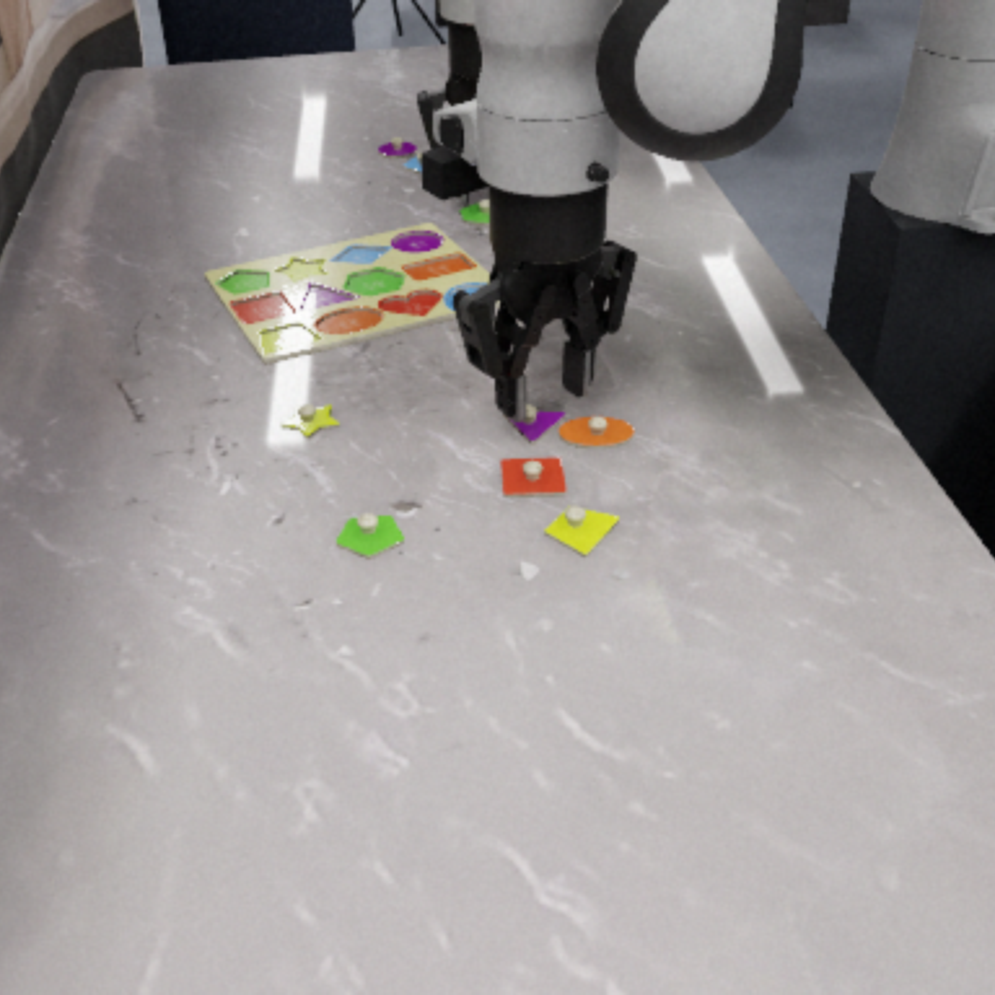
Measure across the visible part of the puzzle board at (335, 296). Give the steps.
True span ≈ 22.6 cm
Edges: (233, 319), (478, 264)
Apparent span = sqrt((478 - 233)^2 + (319 - 264)^2) = 251 px
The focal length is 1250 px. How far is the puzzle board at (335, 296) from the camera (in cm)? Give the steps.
Depth = focal length * true span / apparent span = 1250 * 22.6 / 251 = 112.5 cm
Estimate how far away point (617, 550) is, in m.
0.78
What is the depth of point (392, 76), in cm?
158.0
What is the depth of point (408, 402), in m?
0.93
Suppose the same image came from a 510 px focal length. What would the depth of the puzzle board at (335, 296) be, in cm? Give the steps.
Depth = focal length * true span / apparent span = 510 * 22.6 / 251 = 45.9 cm
